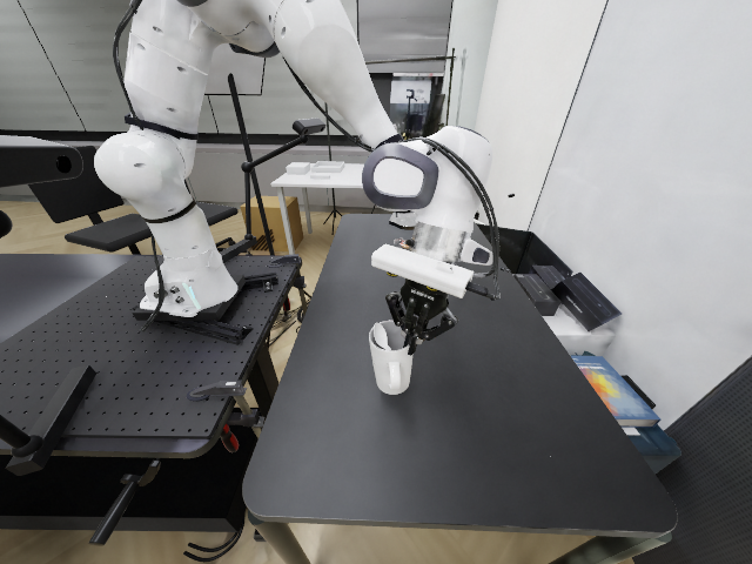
What does the black box located at (581, 299) measure across (mm)? Just the number.

126

